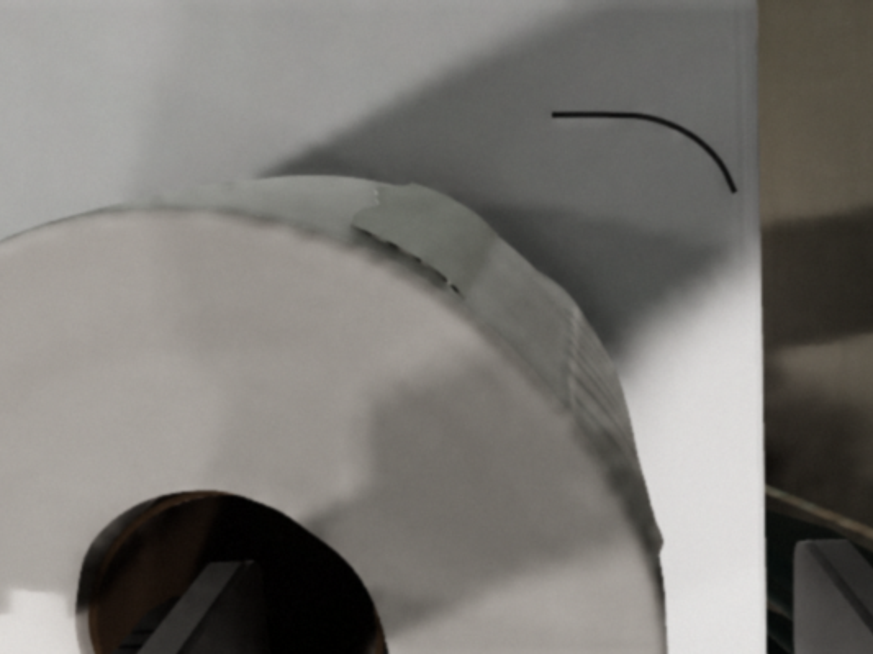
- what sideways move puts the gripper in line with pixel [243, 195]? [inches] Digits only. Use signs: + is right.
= -1.7
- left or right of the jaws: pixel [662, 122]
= right
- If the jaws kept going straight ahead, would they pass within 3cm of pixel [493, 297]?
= no
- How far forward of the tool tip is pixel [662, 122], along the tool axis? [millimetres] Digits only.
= 89
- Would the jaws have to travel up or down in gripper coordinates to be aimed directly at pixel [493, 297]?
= up
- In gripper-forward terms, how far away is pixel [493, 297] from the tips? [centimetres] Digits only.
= 1.1
